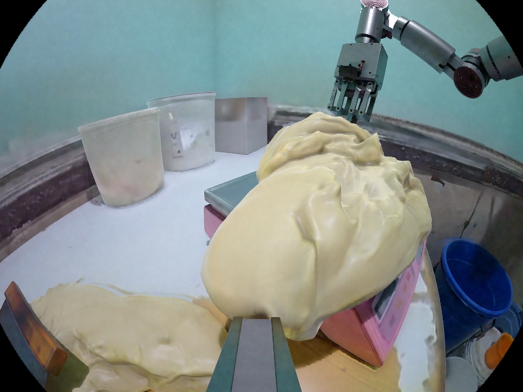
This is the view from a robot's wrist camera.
TCP lateral offset to the point at column 276, row 229: 1.0 centimeters right
gripper tip distance to the point at column 125, row 229: 42.4 centimeters
tool-frame up/down offset to the point at column 434, row 336: 12.5 centimeters down
lateral correction for the point at column 434, row 336: right
sensor-to-point at column 434, row 336 distance: 15.1 centimeters
